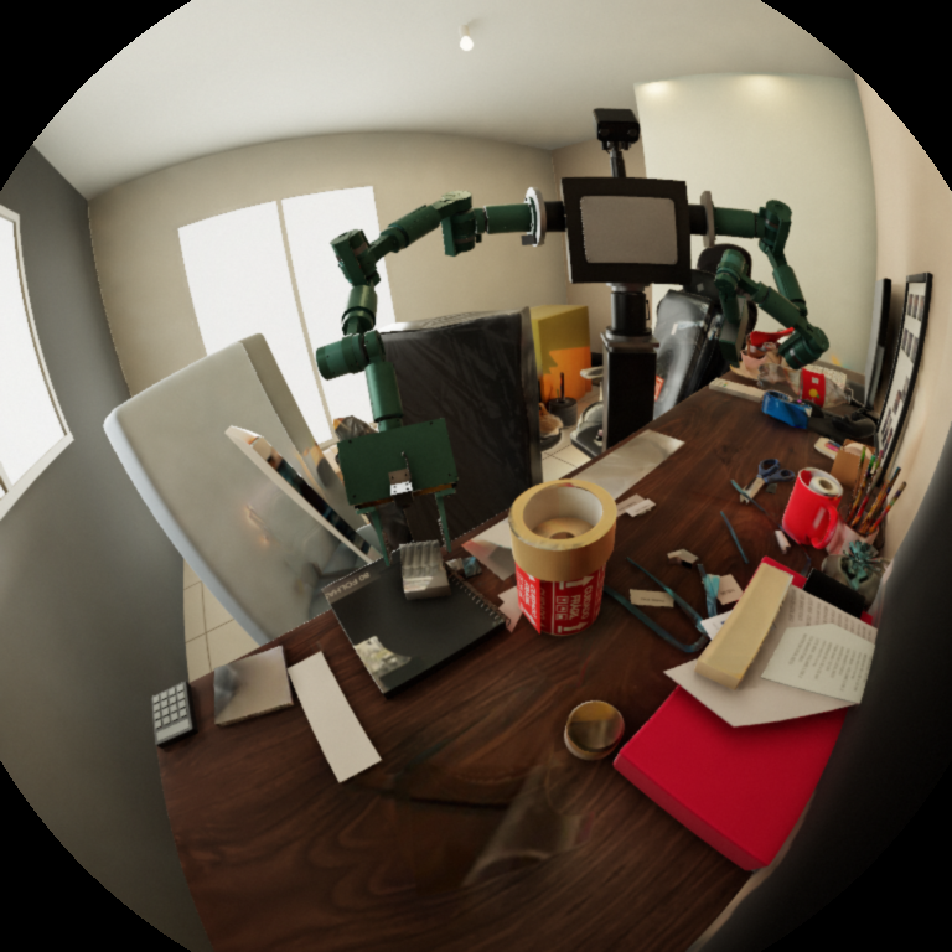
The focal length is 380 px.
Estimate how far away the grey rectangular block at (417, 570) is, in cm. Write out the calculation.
Actual size ≈ 5.7 cm
Opposite edges: (402, 572), (444, 567)
Apparent size = sqrt((444 - 402)^2 + (572 - 567)^2) = 42 px
Depth = focal length * actual size / apparent size = 380 * 5.7 / 42 = 51.6 cm
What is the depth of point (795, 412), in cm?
72.5
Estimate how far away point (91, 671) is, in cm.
59.5
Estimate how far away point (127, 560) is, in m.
1.17
